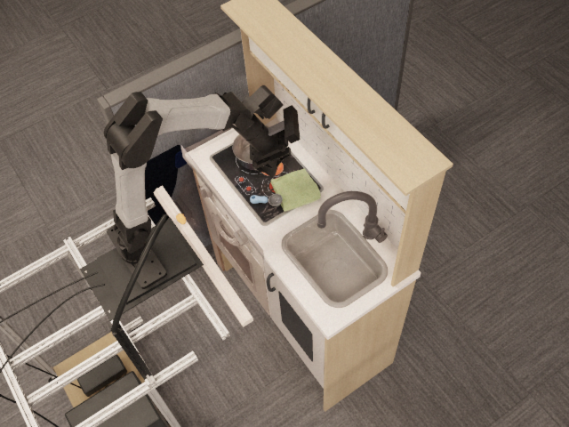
Question: Width of the green cloth greater than 0.04 m?
1. No
2. Yes
Answer: 2

